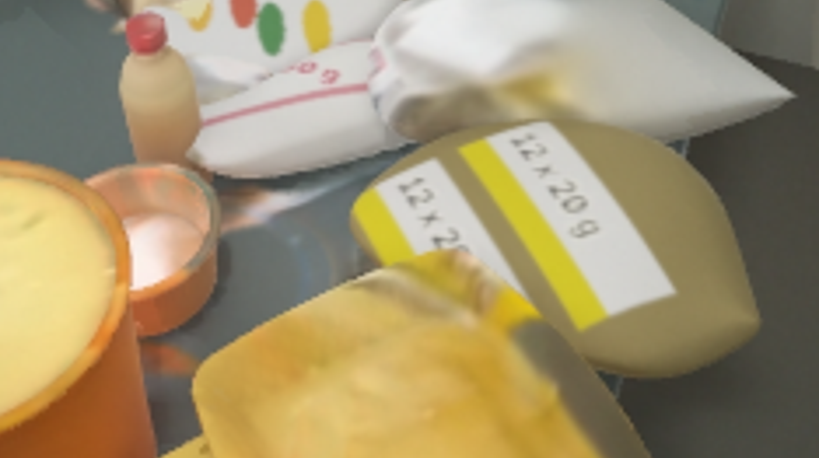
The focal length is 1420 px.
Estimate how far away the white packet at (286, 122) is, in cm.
105.6
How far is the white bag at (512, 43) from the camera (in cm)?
106.9
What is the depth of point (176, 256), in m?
1.001
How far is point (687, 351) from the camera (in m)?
0.886
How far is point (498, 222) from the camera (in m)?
0.933
